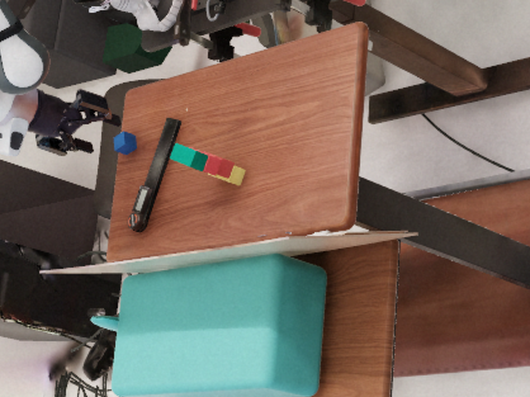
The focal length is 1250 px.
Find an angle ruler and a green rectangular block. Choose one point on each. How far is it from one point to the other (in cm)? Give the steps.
Angle ruler: pixel (140, 221), depth: about 224.2 cm
Green rectangular block: pixel (180, 152), depth: about 205.2 cm
Difference in the image plane: about 14.8 cm
Depth difference = 224.2 - 205.2 = 19.0 cm
Distance = sqrt(difference in the image plane^2 + depth difference^2) = sqrt(14.8^2 + 19.0^2) = 24.1 cm
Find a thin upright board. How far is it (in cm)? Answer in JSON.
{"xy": [246, 251], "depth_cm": 198.5}
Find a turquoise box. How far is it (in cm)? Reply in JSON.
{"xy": [249, 302], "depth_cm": 204.0}
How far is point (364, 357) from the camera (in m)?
2.031
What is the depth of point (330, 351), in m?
2.083
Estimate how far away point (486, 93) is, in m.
2.720
